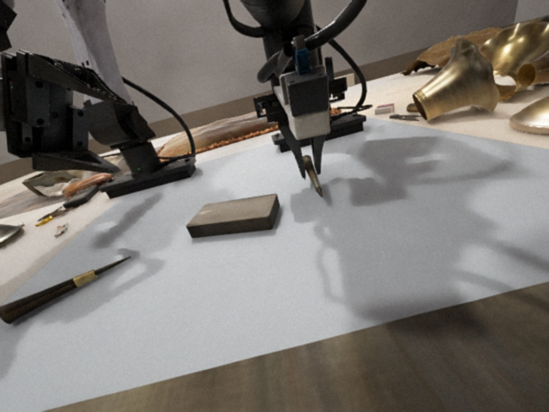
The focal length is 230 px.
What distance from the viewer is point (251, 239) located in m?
0.235

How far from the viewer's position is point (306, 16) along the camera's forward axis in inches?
9.20

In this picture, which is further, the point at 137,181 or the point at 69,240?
the point at 137,181

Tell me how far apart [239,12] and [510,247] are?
5.272 feet

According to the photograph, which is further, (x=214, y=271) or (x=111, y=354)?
(x=214, y=271)

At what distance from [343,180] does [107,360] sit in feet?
0.933

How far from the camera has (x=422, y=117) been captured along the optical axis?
0.461 meters

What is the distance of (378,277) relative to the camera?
0.521ft

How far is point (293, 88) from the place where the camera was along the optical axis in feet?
0.558

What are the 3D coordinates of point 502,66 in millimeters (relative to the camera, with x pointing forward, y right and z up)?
(416, 406, 249)

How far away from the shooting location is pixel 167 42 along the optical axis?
1307 millimetres

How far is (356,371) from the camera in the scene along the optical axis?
114 millimetres

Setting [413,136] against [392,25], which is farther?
[392,25]

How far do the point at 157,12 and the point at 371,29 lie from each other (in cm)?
121.0

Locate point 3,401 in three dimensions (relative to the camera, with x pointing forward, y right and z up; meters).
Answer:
(0.145, -0.168, -0.121)

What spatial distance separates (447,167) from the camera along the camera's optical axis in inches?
10.58

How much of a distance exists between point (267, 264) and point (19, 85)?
29.0 centimetres

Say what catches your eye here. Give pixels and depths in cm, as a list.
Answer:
- sharpening stone (226,214): 26.0 cm
- black mobile phone (76,198): 51.2 cm
- brown handled chisel (311,174): 28.2 cm
- black handled chisel (21,308): 20.8 cm
